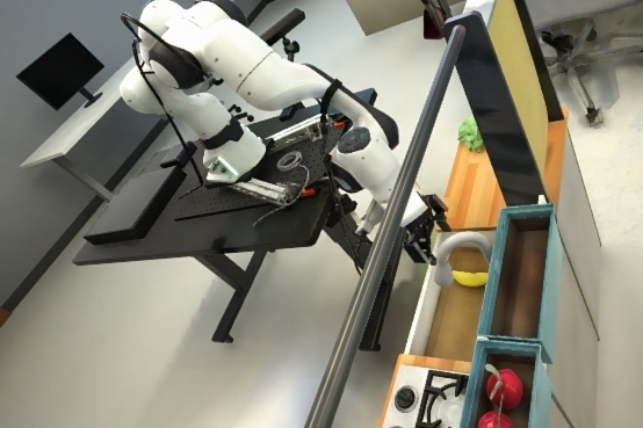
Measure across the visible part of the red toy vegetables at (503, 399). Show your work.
Real size ≈ 4.1 cm
Edges: (491, 400), (520, 398)
Size in the image = √((520 - 491)² + (400 - 398)²) = 29 px
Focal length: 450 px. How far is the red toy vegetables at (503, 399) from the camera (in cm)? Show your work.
Distance from the camera = focal length × real size / size in the image = 450 × 4.1 / 29 = 63.6 cm
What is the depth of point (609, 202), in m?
1.60
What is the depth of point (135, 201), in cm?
163.7
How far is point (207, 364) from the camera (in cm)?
207.0
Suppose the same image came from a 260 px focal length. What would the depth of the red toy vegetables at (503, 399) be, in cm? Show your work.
Distance from the camera = focal length × real size / size in the image = 260 × 4.1 / 29 = 36.8 cm
